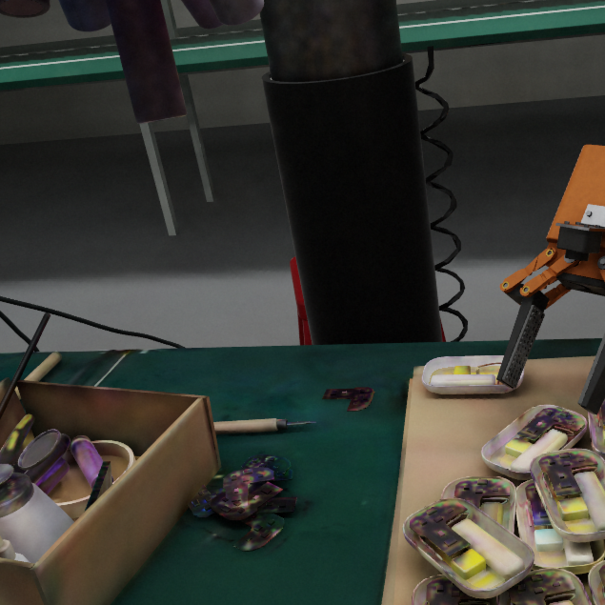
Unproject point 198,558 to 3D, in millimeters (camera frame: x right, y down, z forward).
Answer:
(-70, 176, 567)

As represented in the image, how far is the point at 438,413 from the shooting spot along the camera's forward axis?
668 mm

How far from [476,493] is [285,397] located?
243 millimetres

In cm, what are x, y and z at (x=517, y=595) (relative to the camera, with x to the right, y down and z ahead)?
(12.4, 17.0, 45.6)

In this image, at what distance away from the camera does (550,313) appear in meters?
2.39

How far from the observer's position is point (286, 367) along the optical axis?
0.80 m

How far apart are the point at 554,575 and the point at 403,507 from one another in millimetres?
131

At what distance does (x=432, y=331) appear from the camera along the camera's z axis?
93.7 centimetres

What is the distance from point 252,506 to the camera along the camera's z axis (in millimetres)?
596

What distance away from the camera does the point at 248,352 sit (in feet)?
2.76

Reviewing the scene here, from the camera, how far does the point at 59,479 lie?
674 millimetres

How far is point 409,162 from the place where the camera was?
2.795ft

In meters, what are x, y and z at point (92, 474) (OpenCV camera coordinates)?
(-0.159, 0.134, 0.654)

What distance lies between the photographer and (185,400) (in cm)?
64.9
